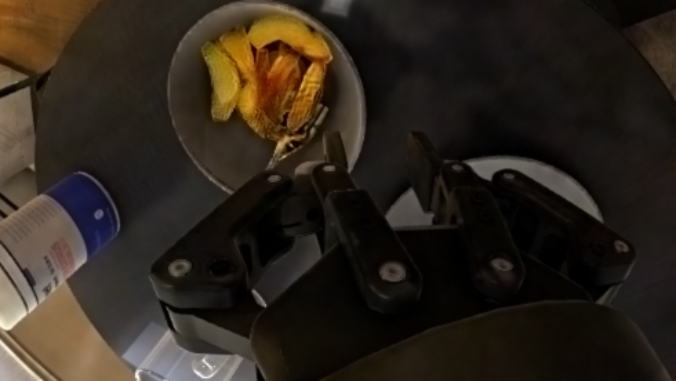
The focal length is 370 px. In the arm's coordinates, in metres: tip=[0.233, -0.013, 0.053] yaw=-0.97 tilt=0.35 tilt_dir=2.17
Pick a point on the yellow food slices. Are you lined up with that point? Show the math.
Yellow food slices: at (232, 71)
Going straight down, the gripper lands at: (400, 94)
Error right in the image ≈ -0.112 m
Error up in the image ≈ 0.019 m
Image right, in the arm's axes = (cos(yaw), sin(yaw)) = (cos(-0.97), sin(-0.97)) = (0.565, -0.825)
Image up, in the arm's axes = (-sin(yaw), cos(yaw)) = (0.825, 0.565)
Move = error right × image right + error up × image up = -0.112 × (0.565, -0.825) + 0.019 × (0.825, 0.565) = (-0.048, 0.103) m
New position = tip + move = (0.233, -0.013) + (-0.048, 0.103) = (0.185, 0.090) m
Distance to move = √((-0.048)² + 0.103²) = 0.114 m
Lined up (within 0.02 m)? 0.114 ≥ 0.02, so no
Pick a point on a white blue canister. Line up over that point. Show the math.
White blue canister: at (61, 224)
Going straight down, the gripper lands at: (400, 94)
Error right in the image ≈ -0.346 m
Error up in the image ≈ -0.141 m
Image right, in the arm's axes = (cos(yaw), sin(yaw)) = (cos(-0.97), sin(-0.97)) = (0.565, -0.825)
Image up, in the arm's axes = (-sin(yaw), cos(yaw)) = (0.825, 0.565)
Move = error right × image right + error up × image up = -0.346 × (0.565, -0.825) + (-0.141) × (0.825, 0.565) = (-0.312, 0.206) m
New position = tip + move = (0.233, -0.013) + (-0.312, 0.206) = (-0.079, 0.193) m
Distance to move = √((-0.312)² + 0.206²) = 0.374 m
Lined up already (within 0.02 m)? 0.374 ≥ 0.02, so no
